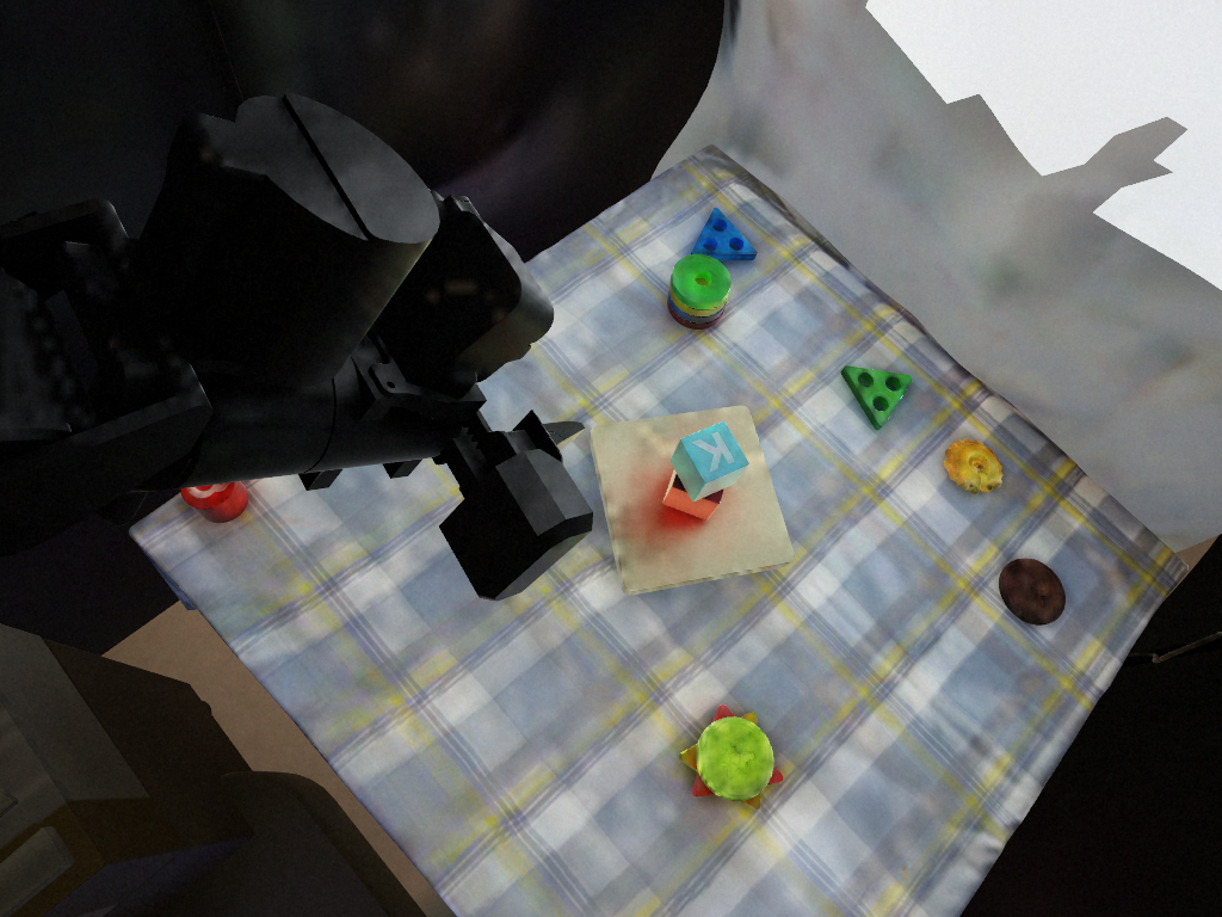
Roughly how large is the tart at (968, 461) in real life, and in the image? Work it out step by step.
True span ≈ 4.3 cm
Endpoints: (951, 444), (995, 488)
Span in pixels = √((995 - 951)² + (488 - 444)²) = 62 px
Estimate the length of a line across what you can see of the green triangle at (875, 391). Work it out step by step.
True span ≈ 4.7 cm
Endpoints: (841, 370), (896, 404)
Span in pixels = √((896 - 841)² + (404 - 370)²) = 65 px
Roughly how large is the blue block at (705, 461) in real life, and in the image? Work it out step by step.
True span ≈ 4.0 cm
Endpoints: (679, 476), (738, 444)
Span in pixels = √((738 - 679)² + (476 - 444)²) = 67 px
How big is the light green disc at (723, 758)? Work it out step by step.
True span ≈ 4.5 cm
Endpoints: (696, 758), (772, 758)
Span in pixels = 772 - 696 = 76 px
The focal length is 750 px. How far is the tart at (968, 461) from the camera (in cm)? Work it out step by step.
Distance = focal length × true span / span in pixels = 750 × 4.3 / 62 = 52.0 cm
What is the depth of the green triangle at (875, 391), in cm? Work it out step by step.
Distance = focal length × true span / span in pixels = 750 × 4.7 / 65 = 54.2 cm
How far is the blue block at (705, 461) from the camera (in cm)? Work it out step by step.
Distance = focal length × true span / span in pixels = 750 × 4.0 / 67 = 44.8 cm
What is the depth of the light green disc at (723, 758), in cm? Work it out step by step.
Distance = focal length × true span / span in pixels = 750 × 4.5 / 76 = 44.4 cm
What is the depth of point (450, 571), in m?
0.479
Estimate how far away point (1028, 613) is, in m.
0.510
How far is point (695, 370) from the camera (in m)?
0.561
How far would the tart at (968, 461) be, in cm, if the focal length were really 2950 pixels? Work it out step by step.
Distance = focal length × true span / span in pixels = 2950 × 4.3 / 62 = 204.6 cm
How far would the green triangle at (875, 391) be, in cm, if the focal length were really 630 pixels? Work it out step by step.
Distance = focal length × true span / span in pixels = 630 × 4.7 / 65 = 45.6 cm
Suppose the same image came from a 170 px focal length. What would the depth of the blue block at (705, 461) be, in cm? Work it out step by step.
Distance = focal length × true span / span in pixels = 170 × 4.0 / 67 = 10.1 cm
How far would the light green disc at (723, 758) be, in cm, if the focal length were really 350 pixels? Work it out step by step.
Distance = focal length × true span / span in pixels = 350 × 4.5 / 76 = 20.7 cm
